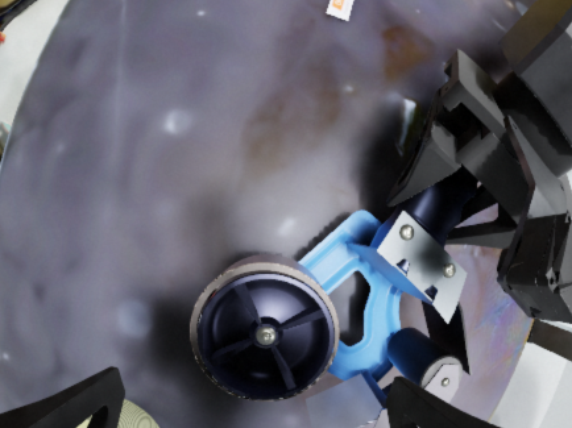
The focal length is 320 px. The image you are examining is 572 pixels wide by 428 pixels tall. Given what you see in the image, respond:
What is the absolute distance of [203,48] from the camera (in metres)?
0.250

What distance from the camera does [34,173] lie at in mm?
233

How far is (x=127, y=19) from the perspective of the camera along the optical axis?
0.246 m

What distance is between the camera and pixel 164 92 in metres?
0.246

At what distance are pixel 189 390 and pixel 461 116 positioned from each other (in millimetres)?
288

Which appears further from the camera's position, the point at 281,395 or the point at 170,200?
the point at 170,200

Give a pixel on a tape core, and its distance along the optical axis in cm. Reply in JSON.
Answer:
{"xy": [277, 264], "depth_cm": 16.5}

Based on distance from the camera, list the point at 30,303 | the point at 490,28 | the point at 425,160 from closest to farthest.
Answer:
the point at 425,160 < the point at 30,303 < the point at 490,28

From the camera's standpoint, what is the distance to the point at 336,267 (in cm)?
21.7

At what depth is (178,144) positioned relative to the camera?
24.5cm

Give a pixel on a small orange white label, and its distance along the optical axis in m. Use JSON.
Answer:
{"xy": [340, 0], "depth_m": 0.259}

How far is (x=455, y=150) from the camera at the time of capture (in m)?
0.136

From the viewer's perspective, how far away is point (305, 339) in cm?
17.5

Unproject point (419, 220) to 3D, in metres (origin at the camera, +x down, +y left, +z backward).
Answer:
(0.002, -0.077, -0.172)

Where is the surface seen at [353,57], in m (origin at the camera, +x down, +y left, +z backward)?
(-0.143, -0.063, -0.260)

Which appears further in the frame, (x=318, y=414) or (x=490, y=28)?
(x=490, y=28)

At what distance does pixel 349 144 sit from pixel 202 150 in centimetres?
12.0

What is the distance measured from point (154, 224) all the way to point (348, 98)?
0.194 meters

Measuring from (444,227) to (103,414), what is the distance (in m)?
0.192
